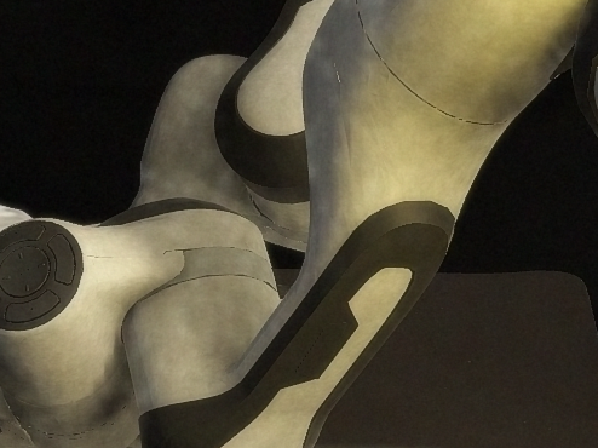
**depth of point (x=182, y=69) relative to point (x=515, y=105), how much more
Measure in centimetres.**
48.3 centimetres

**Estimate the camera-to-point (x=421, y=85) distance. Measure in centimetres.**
108.6 centimetres

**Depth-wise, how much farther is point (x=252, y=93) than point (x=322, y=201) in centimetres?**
31.8 centimetres

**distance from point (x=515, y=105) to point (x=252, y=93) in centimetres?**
37.8 centimetres

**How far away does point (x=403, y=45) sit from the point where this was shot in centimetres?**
108.0 centimetres

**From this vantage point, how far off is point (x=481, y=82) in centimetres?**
107.9 centimetres

